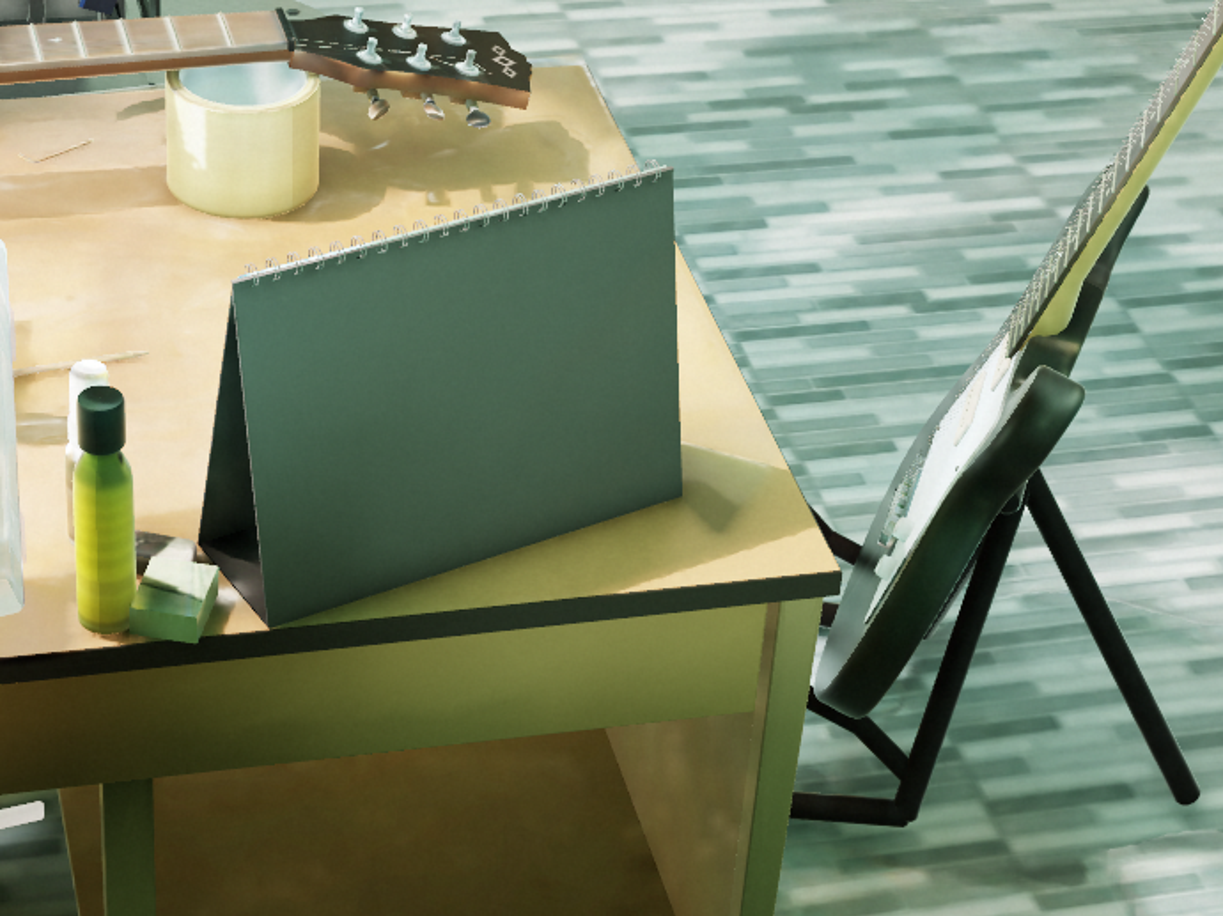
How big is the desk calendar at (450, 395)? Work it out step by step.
Real size ≈ 25.8 cm
Edge pixels: (209, 458), (676, 337)
Size in the image = sqrt((676 - 209)^2 + (458 - 337)^2) = 482 px
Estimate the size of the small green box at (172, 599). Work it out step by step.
Real size ≈ 3.9 cm
Edge pixels: (136, 594), (212, 606)
Size in the image = sqrt((212 - 136)^2 + (606 - 594)^2) = 77 px
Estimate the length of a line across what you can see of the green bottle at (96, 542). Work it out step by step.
Real size ≈ 2.9 cm
Edge pixels: (74, 543), (134, 541)
Size in the image = sqrt((134 - 74)^2 + (543 - 541)^2) = 60 px
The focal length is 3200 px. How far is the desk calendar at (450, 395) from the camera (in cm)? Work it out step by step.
Distance = focal length * real size / size in the image = 3200 * 25.8 / 482 = 171.3 cm
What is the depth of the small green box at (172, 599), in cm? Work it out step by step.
Distance = focal length * real size / size in the image = 3200 * 3.9 / 77 = 162.1 cm
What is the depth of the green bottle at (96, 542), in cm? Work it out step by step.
Distance = focal length * real size / size in the image = 3200 * 2.9 / 60 = 154.7 cm
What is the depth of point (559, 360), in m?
1.674
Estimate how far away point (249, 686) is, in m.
1.677
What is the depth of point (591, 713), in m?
1.751
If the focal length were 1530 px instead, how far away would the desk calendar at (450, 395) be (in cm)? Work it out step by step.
Distance = focal length * real size / size in the image = 1530 * 25.8 / 482 = 81.9 cm
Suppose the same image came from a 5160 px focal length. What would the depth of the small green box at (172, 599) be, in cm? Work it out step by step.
Distance = focal length * real size / size in the image = 5160 * 3.9 / 77 = 261.4 cm
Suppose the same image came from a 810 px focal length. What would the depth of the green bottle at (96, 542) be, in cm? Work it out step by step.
Distance = focal length * real size / size in the image = 810 * 2.9 / 60 = 39.1 cm
